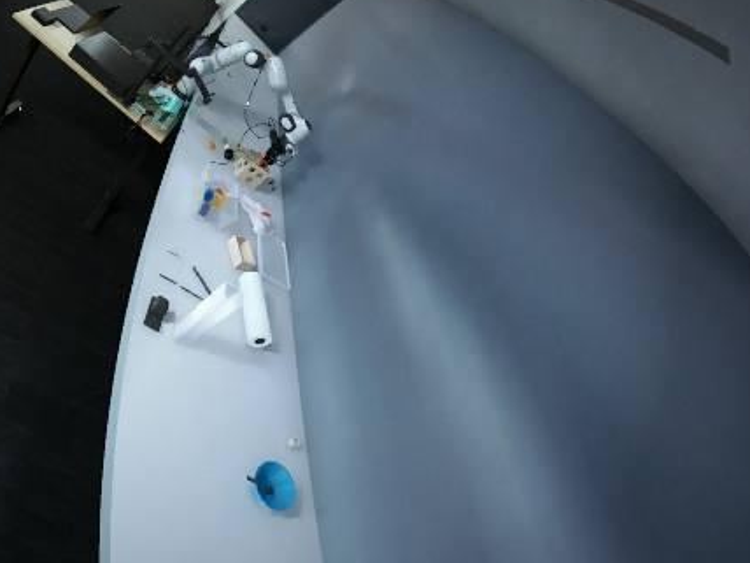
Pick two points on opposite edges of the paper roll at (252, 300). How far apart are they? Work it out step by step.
Actual span ≈ 32.4 cm
Edges: (248, 271), (260, 347)
Span in pixels = √((260 − 248)² + (347 − 271)²) = 77 px
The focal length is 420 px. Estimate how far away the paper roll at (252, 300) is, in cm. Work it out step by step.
Depth = focal length × actual span / span in pixels = 420 × 32.4 / 77 = 176.7 cm
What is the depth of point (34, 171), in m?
2.178
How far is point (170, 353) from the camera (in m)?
1.259
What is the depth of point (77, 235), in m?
2.305
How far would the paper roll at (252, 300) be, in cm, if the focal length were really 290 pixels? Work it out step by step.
Depth = focal length × actual span / span in pixels = 290 × 32.4 / 77 = 122.0 cm
